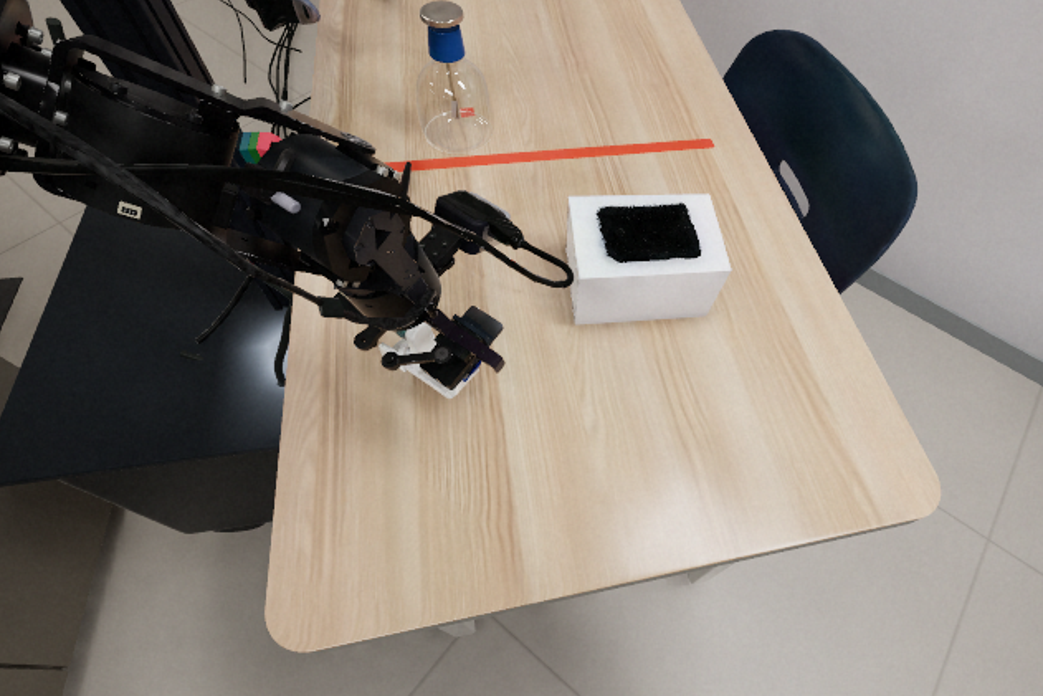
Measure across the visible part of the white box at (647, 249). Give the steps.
Physical size ≈ 13.4 cm
Opposite edges: (644, 195), (652, 320)
Size in the image = √((652 − 644)² + (320 − 195)²) = 125 px
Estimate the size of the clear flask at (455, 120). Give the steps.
Physical size ≈ 10.9 cm
Opposite edges: (452, 63), (457, 156)
Size in the image = √((457 − 452)² + (156 − 63)²) = 93 px
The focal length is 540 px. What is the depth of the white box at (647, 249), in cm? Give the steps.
Depth = focal length × physical size ÷ size in the image = 540 × 13.4 ÷ 125 = 57.9 cm
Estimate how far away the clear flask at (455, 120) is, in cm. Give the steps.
Depth = focal length × physical size ÷ size in the image = 540 × 10.9 ÷ 93 = 63.3 cm
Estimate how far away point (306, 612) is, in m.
0.426
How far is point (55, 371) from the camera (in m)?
0.754
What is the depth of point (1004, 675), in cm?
108.9
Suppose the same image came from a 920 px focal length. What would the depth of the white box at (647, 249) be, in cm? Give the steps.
Depth = focal length × physical size ÷ size in the image = 920 × 13.4 ÷ 125 = 98.6 cm
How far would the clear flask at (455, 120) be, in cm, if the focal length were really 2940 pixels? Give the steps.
Depth = focal length × physical size ÷ size in the image = 2940 × 10.9 ÷ 93 = 344.6 cm
